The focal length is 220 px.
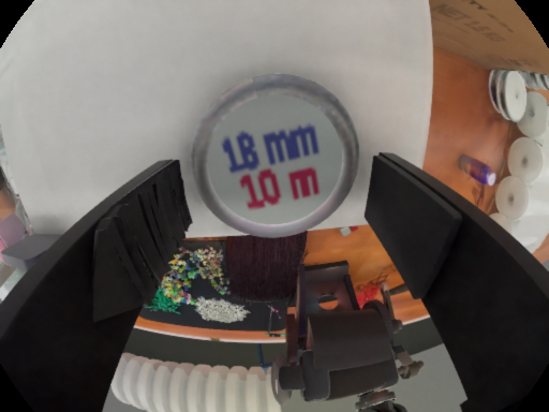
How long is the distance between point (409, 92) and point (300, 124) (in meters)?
0.057

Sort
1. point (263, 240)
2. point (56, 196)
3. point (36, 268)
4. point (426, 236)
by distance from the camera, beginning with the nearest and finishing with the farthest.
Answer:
point (36, 268) → point (426, 236) → point (56, 196) → point (263, 240)

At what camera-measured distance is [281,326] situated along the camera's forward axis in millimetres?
339

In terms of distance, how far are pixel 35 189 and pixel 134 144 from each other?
0.376 feet

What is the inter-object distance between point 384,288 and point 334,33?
0.891 feet

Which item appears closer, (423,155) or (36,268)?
(36,268)

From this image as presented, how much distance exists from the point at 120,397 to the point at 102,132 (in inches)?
8.77

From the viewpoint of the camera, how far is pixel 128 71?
68 mm

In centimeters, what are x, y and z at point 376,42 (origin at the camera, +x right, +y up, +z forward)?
(4.2, 6.7, 6.5)

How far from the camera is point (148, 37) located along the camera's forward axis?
0.061m

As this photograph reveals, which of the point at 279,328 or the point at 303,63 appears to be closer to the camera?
the point at 303,63

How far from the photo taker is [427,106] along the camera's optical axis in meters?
0.076

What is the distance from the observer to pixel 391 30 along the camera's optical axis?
0.061 m

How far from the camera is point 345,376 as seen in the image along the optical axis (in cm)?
14.2

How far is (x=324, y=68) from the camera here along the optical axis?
72 millimetres

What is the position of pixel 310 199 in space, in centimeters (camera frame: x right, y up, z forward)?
(1.3, 0.3, 7.9)

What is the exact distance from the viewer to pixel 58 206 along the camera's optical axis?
0.099m
